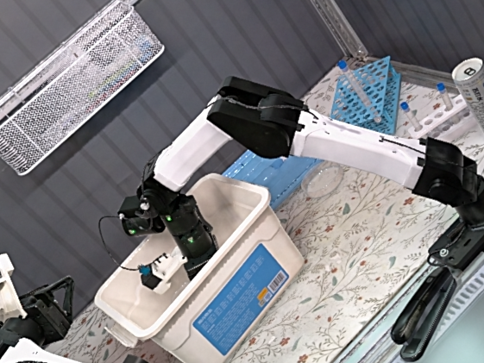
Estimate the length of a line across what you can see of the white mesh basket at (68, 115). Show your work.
Physical size ≈ 14.6 cm
Edge pixels: (47, 62), (93, 114)
Size in the image = √((93 − 47)² + (114 − 62)²) = 69 px
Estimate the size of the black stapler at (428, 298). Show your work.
Physical size ≈ 15.0 cm
Edge pixels: (400, 356), (445, 266)
Size in the image = √((445 − 400)² + (356 − 266)²) = 101 px
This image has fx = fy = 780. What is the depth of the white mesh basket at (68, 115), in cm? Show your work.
Distance = focal length × physical size ÷ size in the image = 780 × 14.6 ÷ 69 = 165.0 cm
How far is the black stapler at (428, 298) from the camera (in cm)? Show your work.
Distance = focal length × physical size ÷ size in the image = 780 × 15.0 ÷ 101 = 115.8 cm
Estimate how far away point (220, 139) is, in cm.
118.0
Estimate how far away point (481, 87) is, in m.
1.281
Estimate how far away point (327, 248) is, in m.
1.418
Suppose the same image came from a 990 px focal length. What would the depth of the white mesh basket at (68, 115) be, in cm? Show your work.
Distance = focal length × physical size ÷ size in the image = 990 × 14.6 ÷ 69 = 209.5 cm
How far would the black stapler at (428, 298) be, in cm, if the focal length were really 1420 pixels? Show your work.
Distance = focal length × physical size ÷ size in the image = 1420 × 15.0 ÷ 101 = 210.9 cm
